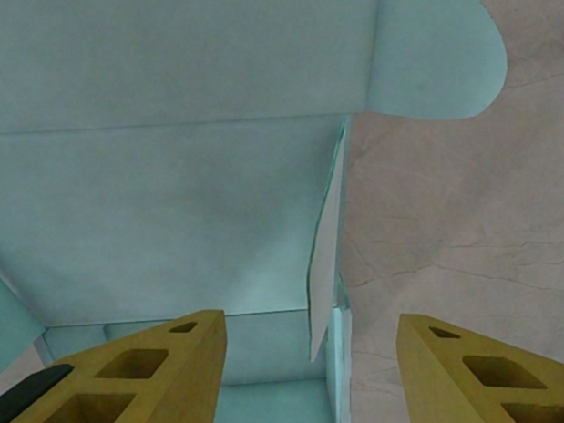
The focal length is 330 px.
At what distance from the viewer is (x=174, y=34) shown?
0.253 feet

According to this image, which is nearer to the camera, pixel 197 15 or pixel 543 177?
pixel 197 15

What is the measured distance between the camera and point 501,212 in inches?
7.90

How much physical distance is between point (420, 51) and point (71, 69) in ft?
0.291

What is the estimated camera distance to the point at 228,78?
0.086m

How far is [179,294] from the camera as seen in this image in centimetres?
15.0

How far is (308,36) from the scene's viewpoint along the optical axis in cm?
7.8

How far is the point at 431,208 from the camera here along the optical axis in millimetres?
197

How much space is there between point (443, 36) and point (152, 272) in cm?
13.0

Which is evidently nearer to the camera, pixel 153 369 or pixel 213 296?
pixel 153 369

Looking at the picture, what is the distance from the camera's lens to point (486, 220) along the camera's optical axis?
203 mm

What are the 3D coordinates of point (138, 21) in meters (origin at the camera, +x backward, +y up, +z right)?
(-0.075, 0.046, -0.034)

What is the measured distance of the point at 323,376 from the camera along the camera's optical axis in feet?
0.803

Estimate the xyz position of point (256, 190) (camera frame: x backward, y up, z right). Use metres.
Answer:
(-0.112, 0.008, -0.009)

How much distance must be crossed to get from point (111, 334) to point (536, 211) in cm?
27.8

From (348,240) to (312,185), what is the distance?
10.1 cm

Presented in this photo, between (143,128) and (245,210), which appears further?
(245,210)

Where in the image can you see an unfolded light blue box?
[137, 102]
